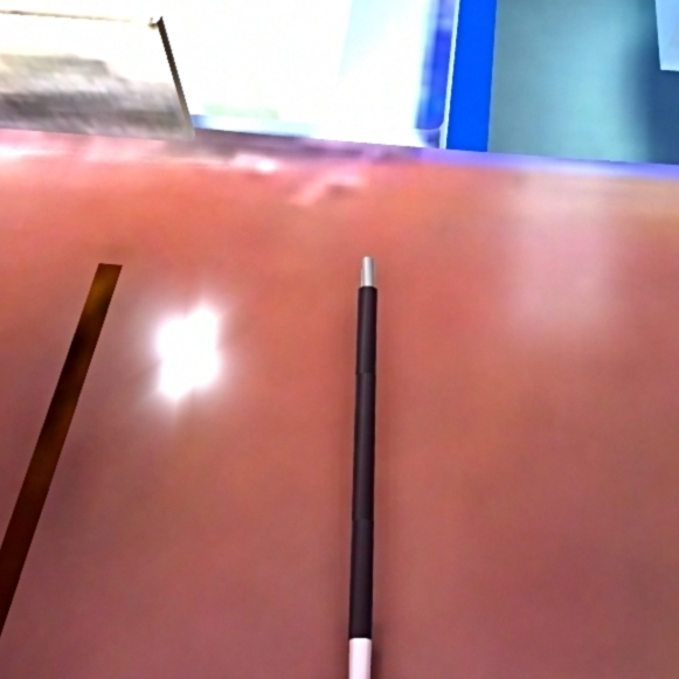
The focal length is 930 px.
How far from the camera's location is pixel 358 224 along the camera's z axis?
0.607ft

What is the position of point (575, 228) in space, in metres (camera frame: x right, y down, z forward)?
(0.047, -0.022, 0.182)

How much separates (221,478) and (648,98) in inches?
45.35

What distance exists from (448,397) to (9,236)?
0.094 meters

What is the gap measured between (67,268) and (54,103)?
3.6 centimetres

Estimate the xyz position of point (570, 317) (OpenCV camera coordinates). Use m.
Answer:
(0.044, -0.004, 0.172)

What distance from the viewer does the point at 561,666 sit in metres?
0.144

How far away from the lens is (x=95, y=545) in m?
0.158

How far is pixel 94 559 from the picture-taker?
157 mm

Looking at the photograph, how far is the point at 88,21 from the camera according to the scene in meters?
0.170

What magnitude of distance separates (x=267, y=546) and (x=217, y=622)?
0.045 feet

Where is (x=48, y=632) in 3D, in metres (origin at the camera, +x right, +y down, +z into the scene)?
(-0.045, 0.045, 0.152)

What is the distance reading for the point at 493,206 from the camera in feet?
0.608

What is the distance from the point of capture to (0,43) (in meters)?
0.178

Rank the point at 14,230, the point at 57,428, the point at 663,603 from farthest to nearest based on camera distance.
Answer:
the point at 14,230
the point at 57,428
the point at 663,603

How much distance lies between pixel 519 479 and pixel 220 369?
5.7cm

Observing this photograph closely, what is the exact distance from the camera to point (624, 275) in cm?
17.6

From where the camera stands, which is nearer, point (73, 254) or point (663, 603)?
point (663, 603)

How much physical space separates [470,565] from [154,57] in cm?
10.9

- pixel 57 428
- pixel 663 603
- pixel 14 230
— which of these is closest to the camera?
pixel 663 603

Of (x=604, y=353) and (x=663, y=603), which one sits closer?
(x=663, y=603)

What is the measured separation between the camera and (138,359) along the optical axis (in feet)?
0.570
